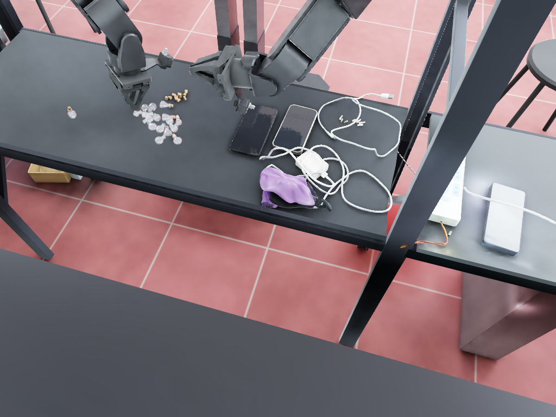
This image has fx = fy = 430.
Figure out whether the black phone at (251, 129) or the open tan box at (53, 178) is nearer the camera. Reply in plain English.
The black phone is closer to the camera.
Please compare the purple cloth pouch at (282, 193) and the mobile touchscreen gadget at (301, 124) and say which is nearer to the camera. Reply in plain English.
The closer one is the purple cloth pouch.
whether the surface at (228, 65) is farther from the viewer than the surface at (64, 163)
True or false?
false
